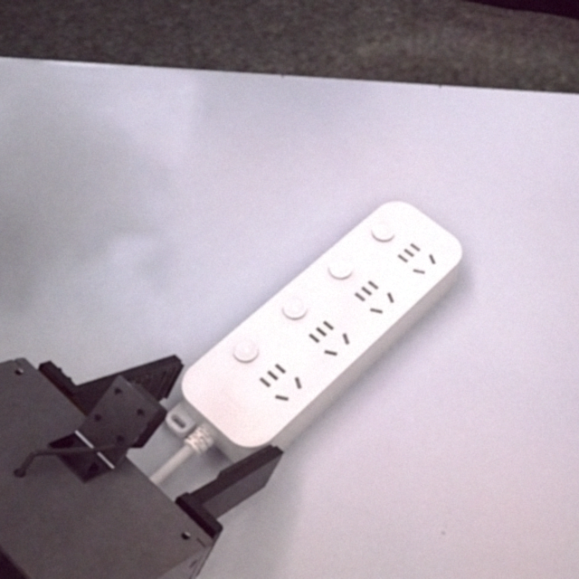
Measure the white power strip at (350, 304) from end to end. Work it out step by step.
True size ~ 21.7 cm
Edge pixels: (191, 449), (438, 225)
Size in pixels = sqrt((438 - 191)**2 + (449 - 225)**2) = 333 px
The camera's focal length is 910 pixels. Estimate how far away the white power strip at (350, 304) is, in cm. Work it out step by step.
Depth = focal length * true size / size in pixels = 910 * 21.7 / 333 = 59.3 cm
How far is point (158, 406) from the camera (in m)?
0.44
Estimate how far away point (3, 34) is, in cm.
162.8
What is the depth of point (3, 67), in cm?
70.4
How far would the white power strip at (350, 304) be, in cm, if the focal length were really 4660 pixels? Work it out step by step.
Depth = focal length * true size / size in pixels = 4660 * 21.7 / 333 = 303.7 cm
